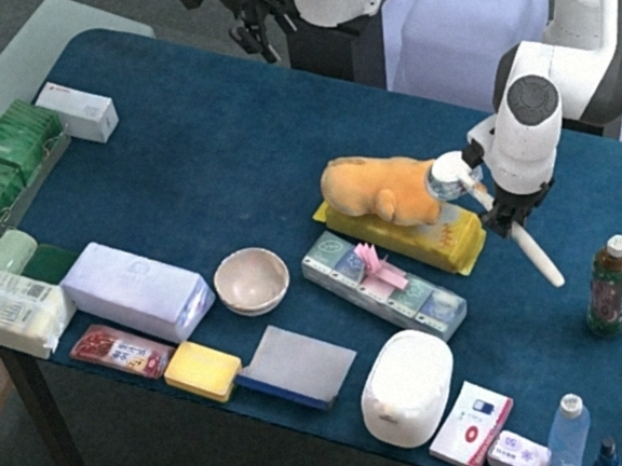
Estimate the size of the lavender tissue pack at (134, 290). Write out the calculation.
True size ≈ 22.9 cm
Opposite edges: (71, 269), (204, 314)
Size in the image = √((204 - 71)² + (314 - 269)²) = 140 px
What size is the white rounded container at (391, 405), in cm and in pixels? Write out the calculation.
True size ≈ 17.5 cm
Opposite edges: (389, 443), (426, 333)
Size in the image = √((426 - 389)² + (443 - 333)²) = 116 px
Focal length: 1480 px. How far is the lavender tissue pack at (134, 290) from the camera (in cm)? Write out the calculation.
Distance = focal length × true size / size in the image = 1480 × 22.9 / 140 = 242.1 cm
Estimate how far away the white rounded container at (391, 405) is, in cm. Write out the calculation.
Distance = focal length × true size / size in the image = 1480 × 17.5 / 116 = 223.3 cm
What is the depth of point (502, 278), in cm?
244.7
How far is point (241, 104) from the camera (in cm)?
270.4
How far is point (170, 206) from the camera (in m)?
2.582
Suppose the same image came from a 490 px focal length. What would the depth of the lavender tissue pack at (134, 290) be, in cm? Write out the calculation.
Distance = focal length × true size / size in the image = 490 × 22.9 / 140 = 80.2 cm
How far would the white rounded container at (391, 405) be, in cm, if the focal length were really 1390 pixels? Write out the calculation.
Distance = focal length × true size / size in the image = 1390 × 17.5 / 116 = 209.7 cm
